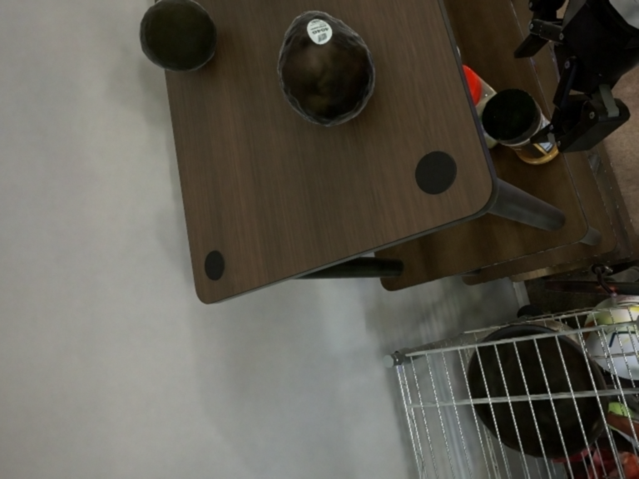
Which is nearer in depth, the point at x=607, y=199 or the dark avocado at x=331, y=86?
dark avocado at x=331, y=86
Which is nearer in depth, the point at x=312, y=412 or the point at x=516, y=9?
point at x=312, y=412
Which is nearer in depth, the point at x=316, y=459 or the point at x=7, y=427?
point at x=7, y=427
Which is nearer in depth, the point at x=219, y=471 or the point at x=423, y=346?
point at x=219, y=471
